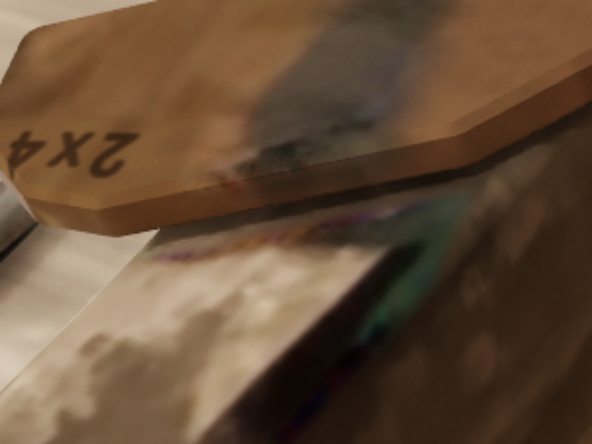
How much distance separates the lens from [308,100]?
2.328ft

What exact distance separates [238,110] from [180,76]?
1.14 inches

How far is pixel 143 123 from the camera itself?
730 millimetres

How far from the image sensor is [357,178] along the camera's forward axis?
693mm

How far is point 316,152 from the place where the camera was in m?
0.692

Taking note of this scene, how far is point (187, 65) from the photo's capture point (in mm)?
743

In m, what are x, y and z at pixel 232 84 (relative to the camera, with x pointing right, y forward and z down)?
(-0.017, 0.728, -0.036)

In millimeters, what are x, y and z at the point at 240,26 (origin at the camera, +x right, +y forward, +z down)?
(-15, 748, -53)

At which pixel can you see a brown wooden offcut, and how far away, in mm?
(306, 123), 702 mm

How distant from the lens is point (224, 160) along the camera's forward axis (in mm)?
703

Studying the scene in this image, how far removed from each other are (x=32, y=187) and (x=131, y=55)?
53 mm

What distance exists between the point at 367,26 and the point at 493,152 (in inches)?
2.36

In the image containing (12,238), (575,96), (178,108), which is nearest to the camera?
(575,96)

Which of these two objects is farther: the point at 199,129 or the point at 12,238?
the point at 12,238

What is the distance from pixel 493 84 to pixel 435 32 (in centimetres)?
3.3

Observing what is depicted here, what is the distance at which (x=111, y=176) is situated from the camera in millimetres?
717

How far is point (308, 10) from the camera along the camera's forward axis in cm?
74.1
